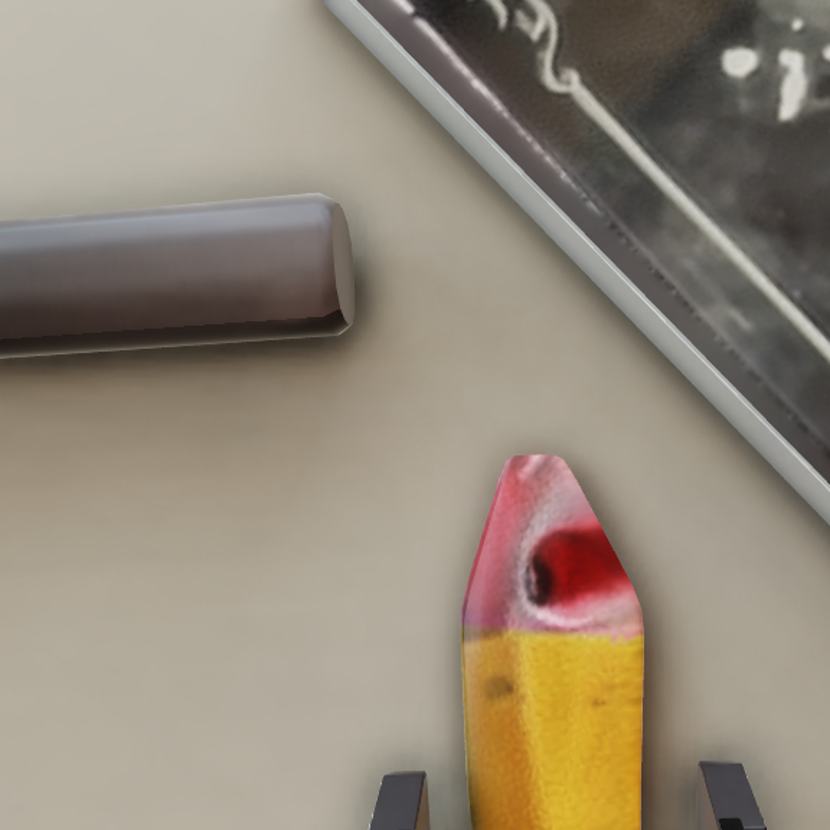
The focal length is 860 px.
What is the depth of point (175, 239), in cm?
17.0
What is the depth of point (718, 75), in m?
0.181
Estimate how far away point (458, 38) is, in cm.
18.2
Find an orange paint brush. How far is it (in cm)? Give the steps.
Location: (565, 657)
Endpoints: (461, 641), (644, 641)
Span in pixels = 644 − 461 = 183 px
Physical span ≈ 3.8 cm
Depth = focal length × physical span ÷ span in pixels = 860 × 3.8 ÷ 183 = 17.9 cm
